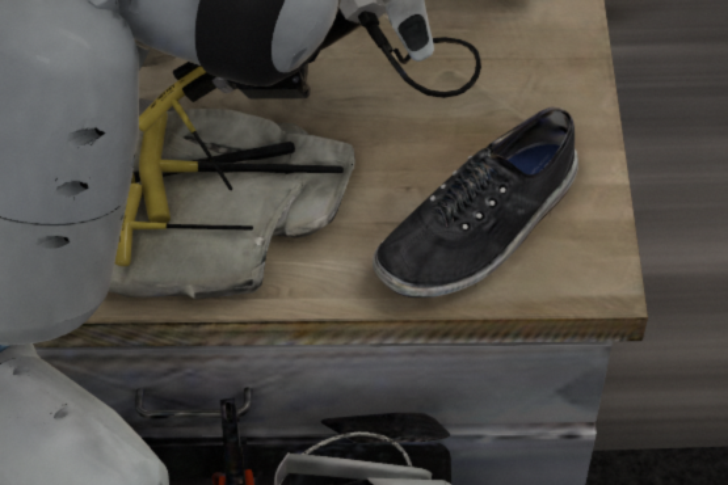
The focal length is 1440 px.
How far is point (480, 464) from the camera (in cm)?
147.2
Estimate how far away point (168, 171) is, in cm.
132.2
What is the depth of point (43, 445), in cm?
84.0
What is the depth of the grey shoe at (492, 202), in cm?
133.4
